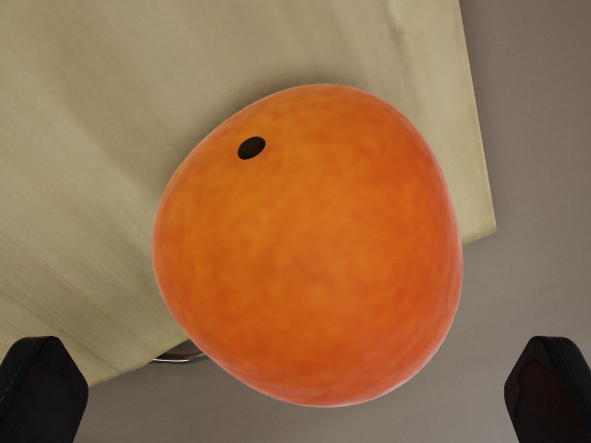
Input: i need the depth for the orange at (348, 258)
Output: 7.7cm
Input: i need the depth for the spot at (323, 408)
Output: 28.7cm
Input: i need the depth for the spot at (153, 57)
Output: 11.6cm
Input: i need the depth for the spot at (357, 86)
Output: 12.9cm
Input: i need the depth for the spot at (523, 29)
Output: 14.1cm
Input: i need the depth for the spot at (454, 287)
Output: 9.7cm
